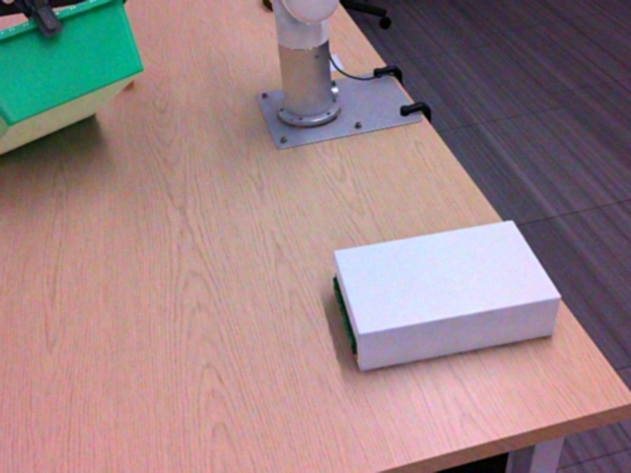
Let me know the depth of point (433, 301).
~91 centimetres
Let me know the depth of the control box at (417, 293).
~92 centimetres
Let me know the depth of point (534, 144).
~260 centimetres
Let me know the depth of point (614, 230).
~221 centimetres
